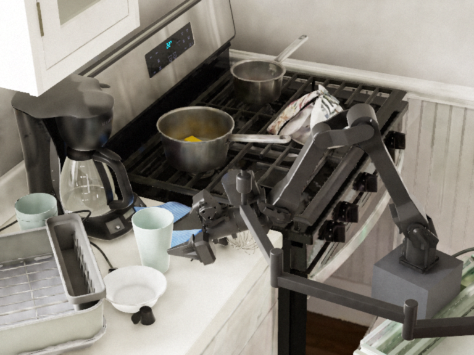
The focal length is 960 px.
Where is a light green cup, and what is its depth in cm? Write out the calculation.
Location: (153, 247)
Endpoints: (135, 237), (171, 241)
Span in pixels = sqrt((171 - 135)^2 + (241 - 237)^2) = 36 px
Real span: about 7.6 cm
Distance = focal length * real span / span in pixels = 960 * 7.6 / 36 = 202.7 cm
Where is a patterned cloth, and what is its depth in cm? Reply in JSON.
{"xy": [323, 113], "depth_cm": 246.3}
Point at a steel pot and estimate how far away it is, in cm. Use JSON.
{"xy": [182, 156], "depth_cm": 233.1}
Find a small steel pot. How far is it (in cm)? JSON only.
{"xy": [266, 76], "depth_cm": 277.0}
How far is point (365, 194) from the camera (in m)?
2.581
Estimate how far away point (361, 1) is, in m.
2.791
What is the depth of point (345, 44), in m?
2.877
